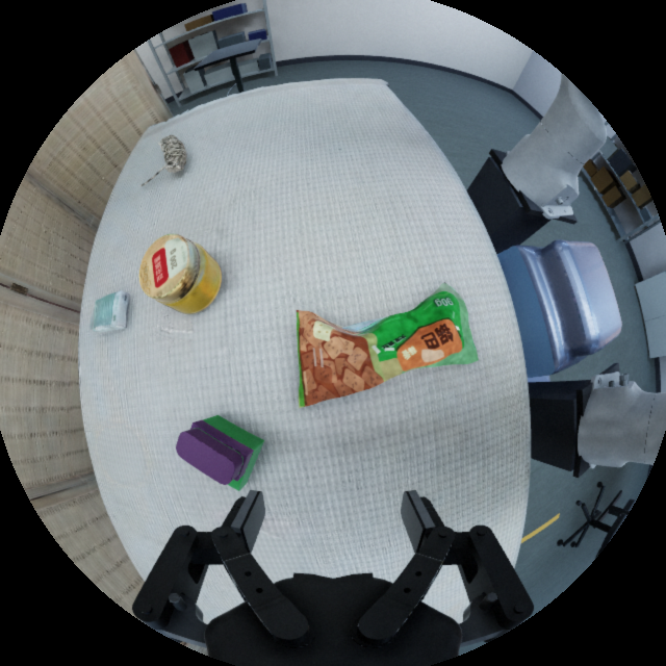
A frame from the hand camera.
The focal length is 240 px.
Along the viewing direction, how far away is the grey flat-topped furniture near x=238, y=82 (inches)? Round it.
It's 29 inches away.
Is the yellow jar near x=202, y=297 at less than 20 inches from the camera?
yes
distance camera the surface at x=359, y=468
(in inches) Round it.
Roughly 9 inches from the viewpoint.
Is the camera more than 10 inches away from the purple brick near x=196, y=450?
no
What depth would a depth sensor at the camera report for the surface at x=167, y=488 (inches)? Round it.
I'd say 9 inches.
How far apart are the surface at x=167, y=488 and the yellow jar near x=202, y=297 in real space, point to point (inches)? Round it.
approx 11 inches
Report the depth value at the surface at x=591, y=406. (in inches) Round it.
I'd estimate 9 inches.
